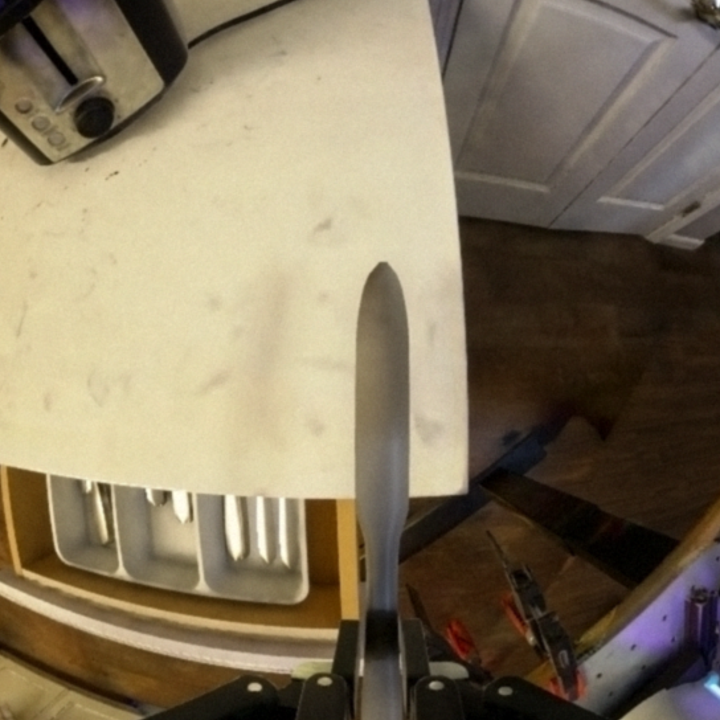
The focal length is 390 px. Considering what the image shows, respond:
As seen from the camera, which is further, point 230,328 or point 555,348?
point 555,348

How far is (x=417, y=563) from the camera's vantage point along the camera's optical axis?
1046 millimetres

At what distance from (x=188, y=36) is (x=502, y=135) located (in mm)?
726

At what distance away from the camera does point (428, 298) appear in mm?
205

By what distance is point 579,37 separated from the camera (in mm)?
424

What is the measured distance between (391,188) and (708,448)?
1.658 m

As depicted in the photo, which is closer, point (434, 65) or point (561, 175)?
point (434, 65)

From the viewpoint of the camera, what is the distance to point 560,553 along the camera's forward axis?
40.92 inches

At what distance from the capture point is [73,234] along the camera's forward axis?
213 mm

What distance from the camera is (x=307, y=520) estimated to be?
355 millimetres

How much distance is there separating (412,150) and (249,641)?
15.13 inches

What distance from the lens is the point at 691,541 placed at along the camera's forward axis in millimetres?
245

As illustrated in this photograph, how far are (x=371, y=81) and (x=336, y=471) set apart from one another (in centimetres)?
25.4

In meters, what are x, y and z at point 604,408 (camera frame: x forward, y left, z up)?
(1.097, -0.797, -0.157)

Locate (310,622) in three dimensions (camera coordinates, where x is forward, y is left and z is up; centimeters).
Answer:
(27.1, 4.4, -21.7)

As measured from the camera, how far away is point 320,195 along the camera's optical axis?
0.213 metres

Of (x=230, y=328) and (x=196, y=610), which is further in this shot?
(x=196, y=610)
